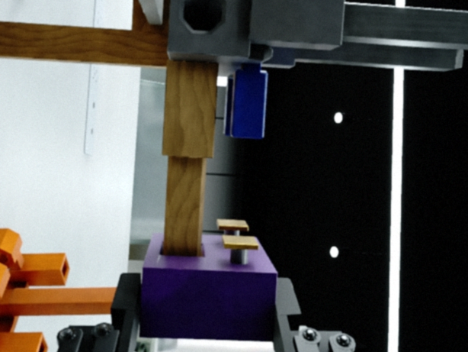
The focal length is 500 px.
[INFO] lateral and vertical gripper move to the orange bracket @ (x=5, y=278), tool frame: left: 119 mm, then down: 71 mm
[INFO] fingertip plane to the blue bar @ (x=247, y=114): 15 mm
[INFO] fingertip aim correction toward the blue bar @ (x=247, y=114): right: 15 mm, then up: 64 mm
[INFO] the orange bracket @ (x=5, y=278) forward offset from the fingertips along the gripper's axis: 105 mm
